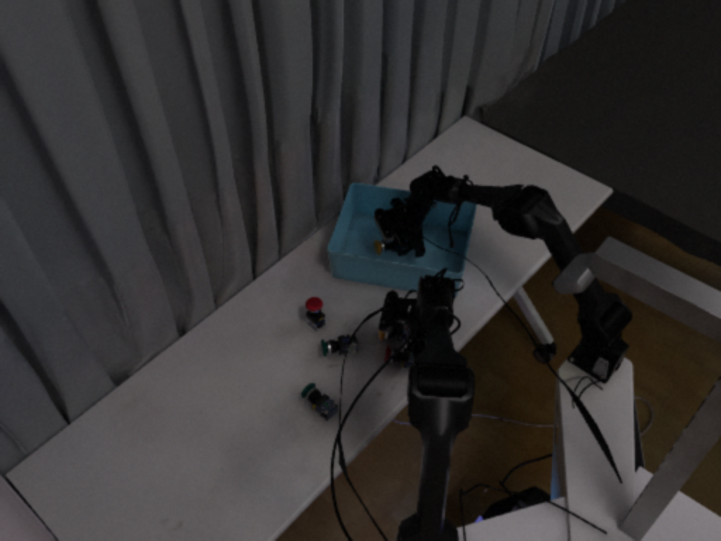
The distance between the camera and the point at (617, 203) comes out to 1.95m.
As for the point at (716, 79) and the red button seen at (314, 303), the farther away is the point at (716, 79).
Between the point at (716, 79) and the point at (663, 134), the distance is 0.35m.
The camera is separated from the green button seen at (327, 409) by 1.47m.
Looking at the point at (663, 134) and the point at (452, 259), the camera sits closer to the point at (452, 259).
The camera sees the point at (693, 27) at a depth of 2.43m.
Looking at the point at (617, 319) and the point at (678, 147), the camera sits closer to the point at (617, 319).
